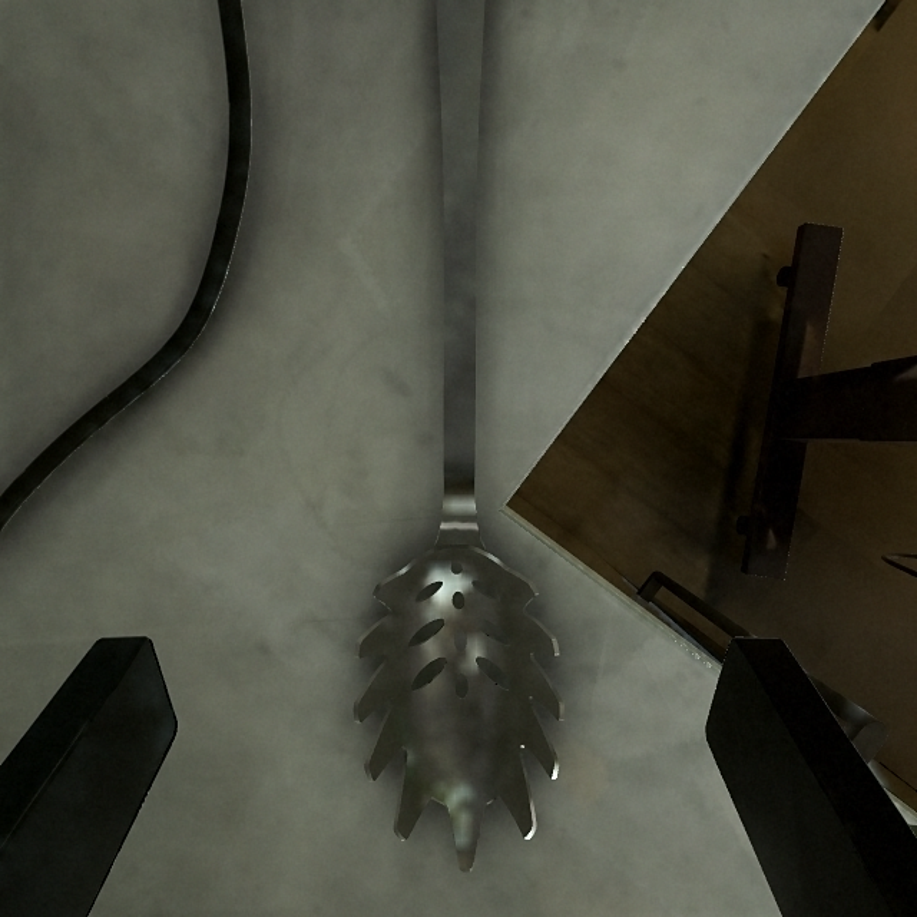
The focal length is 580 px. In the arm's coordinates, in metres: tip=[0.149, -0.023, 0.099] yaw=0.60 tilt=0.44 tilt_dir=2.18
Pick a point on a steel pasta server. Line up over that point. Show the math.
Steel pasta server: pixel (442, 752)
Where the gripper would land: (449, 540)
Error right in the picture ≈ -0.003 m
Error up in the picture ≈ -0.073 m
Picture right, in the arm's axes = (cos(yaw), sin(yaw)) = (cos(0.60), sin(0.60)) = (0.825, 0.565)
Picture up, in the arm's axes = (-sin(yaw), cos(yaw)) = (-0.565, 0.825)
Move = error right × picture right + error up × picture up = -0.003 × (0.825, 0.565) + (-0.073) × (-0.565, 0.825) = (0.039, -0.062) m
New position = tip + move = (0.149, -0.023) + (0.039, -0.062) = (0.188, -0.085) m
Length of the move = √(0.039² + (-0.062)²) = 0.073 m
Lined up before the move (within 0.02 m)? 0.073 ≥ 0.02, so no
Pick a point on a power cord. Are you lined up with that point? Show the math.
Power cord: pixel (229, 15)
Where the gripper would land: (449, 540)
Error right in the picture ≈ -0.064 m
Error up in the picture ≈ 0.155 m
Picture right, in the arm's axes = (cos(yaw), sin(yaw)) = (cos(0.60), sin(0.60)) = (0.825, 0.565)
Picture up, in the arm's axes = (-sin(yaw), cos(yaw)) = (-0.565, 0.825)
Move = error right × picture right + error up × picture up = -0.064 × (0.825, 0.565) + 0.155 × (-0.565, 0.825) = (-0.140, 0.092) m
New position = tip + move = (0.149, -0.023) + (-0.140, 0.092) = (0.009, 0.069) m
Length of the move = √((-0.140)² + 0.092²) = 0.168 m
Lined up (within 0.02 m)? 0.168 ≥ 0.02, so no
